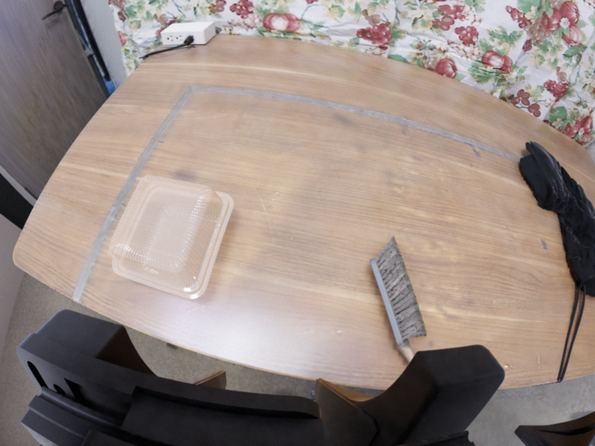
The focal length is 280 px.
How far is the crumpled black cloth at (557, 187) from me, looking through this camera?
around 40.8 cm
I want to know how far the clear clamshell container at (171, 215) is from the camera.
around 28.1 cm
does the camera sit more than 30 cm from the white power strip box at (197, 29)
(yes/no)
yes
I'd like the distance from the camera to the grey brush at (400, 291).
around 31.0 cm
